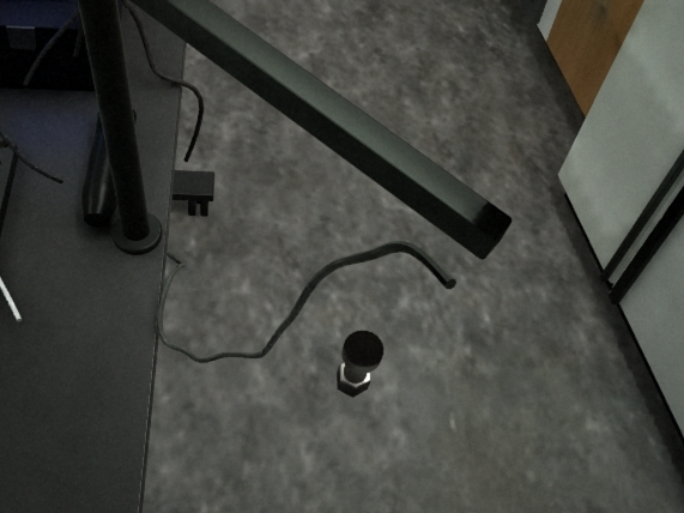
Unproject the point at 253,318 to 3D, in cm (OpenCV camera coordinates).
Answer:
(-18.7, 13.1, 173.8)

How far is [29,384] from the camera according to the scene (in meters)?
0.75

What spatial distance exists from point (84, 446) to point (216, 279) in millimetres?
1068

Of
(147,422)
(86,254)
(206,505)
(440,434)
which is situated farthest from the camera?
(440,434)

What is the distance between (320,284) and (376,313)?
0.14 meters

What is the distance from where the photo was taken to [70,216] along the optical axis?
0.86 m

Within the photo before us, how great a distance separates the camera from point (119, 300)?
0.81m

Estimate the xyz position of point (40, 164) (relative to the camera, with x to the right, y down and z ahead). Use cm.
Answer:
(-32.5, -9.9, 89.3)

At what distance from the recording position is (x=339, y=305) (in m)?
1.78

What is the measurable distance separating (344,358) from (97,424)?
484 millimetres

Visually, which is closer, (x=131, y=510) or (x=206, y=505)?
(x=131, y=510)

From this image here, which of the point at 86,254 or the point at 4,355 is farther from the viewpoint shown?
the point at 86,254

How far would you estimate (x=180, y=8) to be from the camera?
46.9 centimetres

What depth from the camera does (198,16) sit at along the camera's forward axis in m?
0.47

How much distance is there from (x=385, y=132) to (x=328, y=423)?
1.24 meters

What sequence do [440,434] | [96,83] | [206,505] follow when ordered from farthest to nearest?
[440,434] > [206,505] > [96,83]

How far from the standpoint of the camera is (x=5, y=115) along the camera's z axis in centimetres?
92.7

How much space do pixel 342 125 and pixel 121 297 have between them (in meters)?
0.44

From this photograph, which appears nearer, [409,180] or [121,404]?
[409,180]

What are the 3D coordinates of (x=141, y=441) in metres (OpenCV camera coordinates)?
(-0.177, 0.164, 0.732)

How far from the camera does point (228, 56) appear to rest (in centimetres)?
46.6

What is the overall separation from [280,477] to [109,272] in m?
0.83

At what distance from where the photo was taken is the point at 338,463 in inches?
61.77
